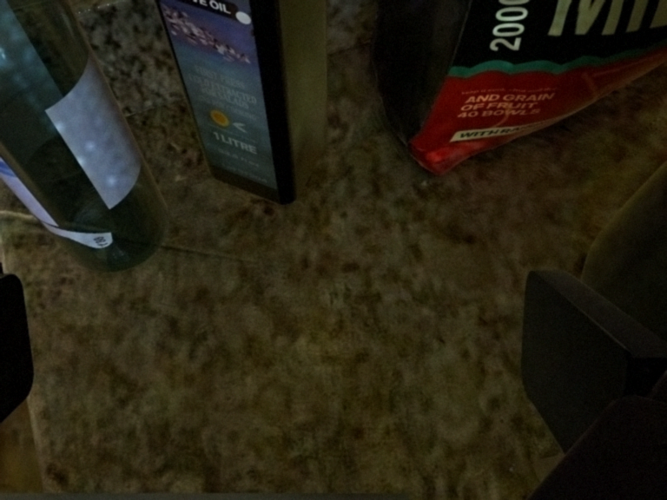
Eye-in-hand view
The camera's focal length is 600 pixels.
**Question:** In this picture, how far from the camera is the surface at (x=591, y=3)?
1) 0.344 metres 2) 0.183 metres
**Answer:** 1)

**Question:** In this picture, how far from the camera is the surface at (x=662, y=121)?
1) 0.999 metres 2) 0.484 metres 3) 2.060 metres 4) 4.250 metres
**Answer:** 2)

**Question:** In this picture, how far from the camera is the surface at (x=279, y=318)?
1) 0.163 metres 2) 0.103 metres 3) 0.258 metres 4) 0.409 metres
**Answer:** 4)

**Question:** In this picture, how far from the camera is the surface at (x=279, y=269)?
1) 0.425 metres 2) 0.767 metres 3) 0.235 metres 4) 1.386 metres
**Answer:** 1)

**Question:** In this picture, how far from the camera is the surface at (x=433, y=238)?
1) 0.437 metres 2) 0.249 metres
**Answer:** 1)

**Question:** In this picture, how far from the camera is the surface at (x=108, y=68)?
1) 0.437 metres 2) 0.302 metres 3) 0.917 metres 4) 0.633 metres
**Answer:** 1)

